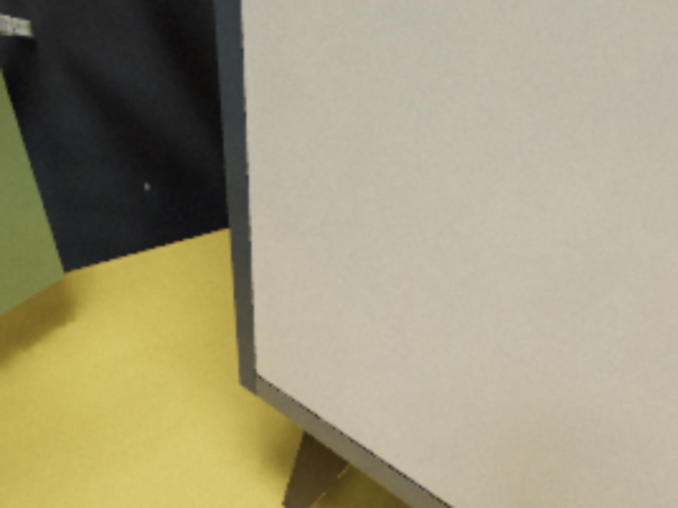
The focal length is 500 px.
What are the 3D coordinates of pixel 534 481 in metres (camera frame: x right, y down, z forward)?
(0.071, 0.084, 0.164)

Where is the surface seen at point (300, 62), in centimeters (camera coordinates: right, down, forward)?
(-1.3, -5.8, 19.8)

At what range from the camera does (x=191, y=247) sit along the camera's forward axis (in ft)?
2.476

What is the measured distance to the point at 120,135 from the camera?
101.2 cm

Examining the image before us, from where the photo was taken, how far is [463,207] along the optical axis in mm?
164

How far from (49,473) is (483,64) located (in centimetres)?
39.6

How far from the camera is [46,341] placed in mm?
517

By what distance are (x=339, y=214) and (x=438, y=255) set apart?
45 millimetres

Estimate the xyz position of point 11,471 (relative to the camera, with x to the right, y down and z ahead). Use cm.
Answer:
(-25.0, 17.1, 35.7)

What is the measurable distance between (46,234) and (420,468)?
1.447 ft

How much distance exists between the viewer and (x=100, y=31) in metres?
0.915

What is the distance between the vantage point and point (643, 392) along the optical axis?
13.4 centimetres

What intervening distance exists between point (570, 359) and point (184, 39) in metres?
0.844

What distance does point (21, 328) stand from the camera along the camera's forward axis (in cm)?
53.5

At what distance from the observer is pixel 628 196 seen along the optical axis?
5.18 inches

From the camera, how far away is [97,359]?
49.5 cm
